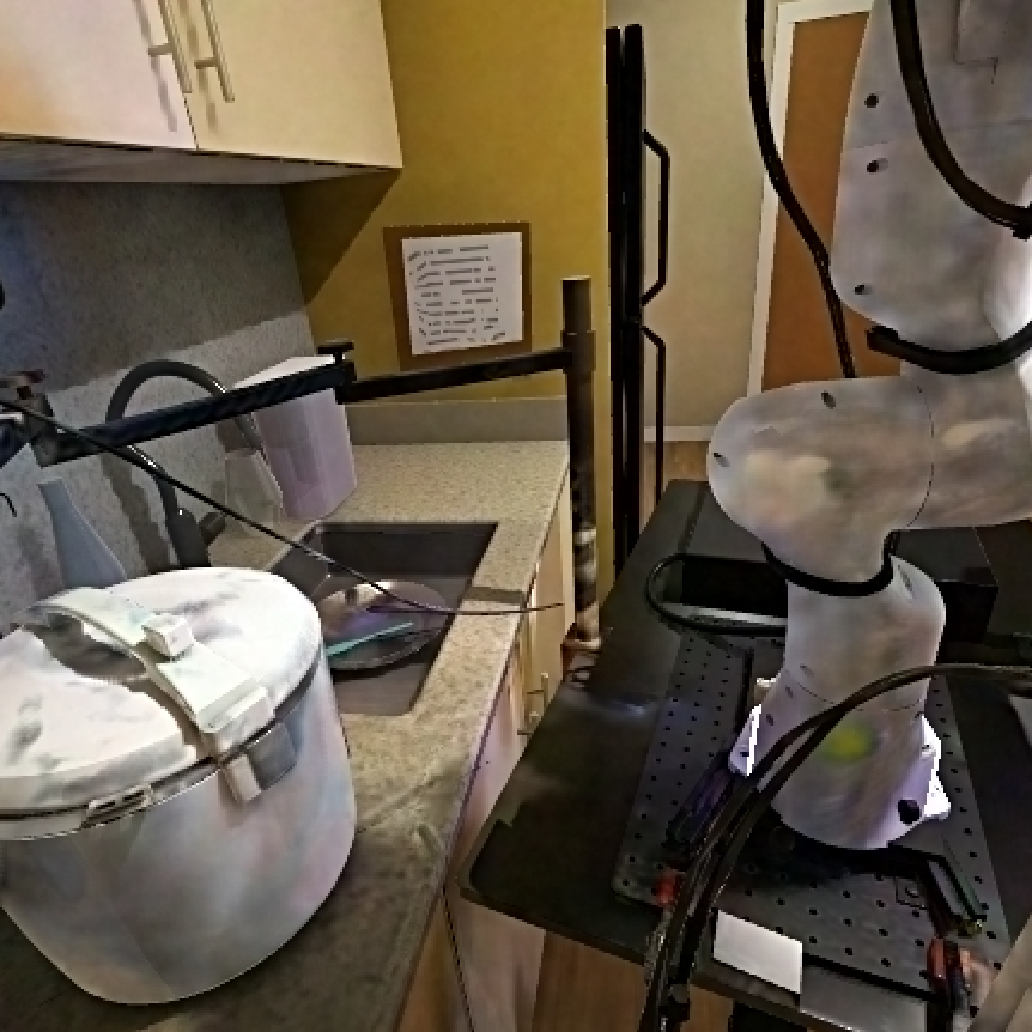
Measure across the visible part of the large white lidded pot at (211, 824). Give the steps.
Actual span ≈ 29.9 cm
Edges: (90, 587), (183, 998)
Span in the image = √((183 - 90)² + (998 - 587)²) = 421 px
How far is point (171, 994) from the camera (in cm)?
47.2
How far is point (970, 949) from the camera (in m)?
0.516
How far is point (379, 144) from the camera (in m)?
1.244
